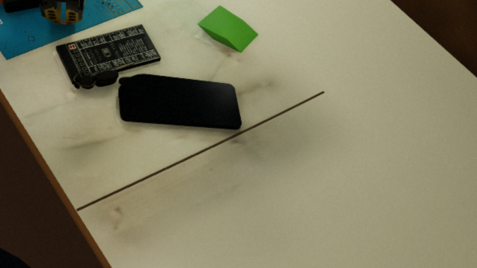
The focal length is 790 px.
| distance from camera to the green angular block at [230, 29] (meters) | 1.28 |
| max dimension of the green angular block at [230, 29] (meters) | 0.08 |
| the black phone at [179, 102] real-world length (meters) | 0.18 |
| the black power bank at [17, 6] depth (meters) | 1.25 |
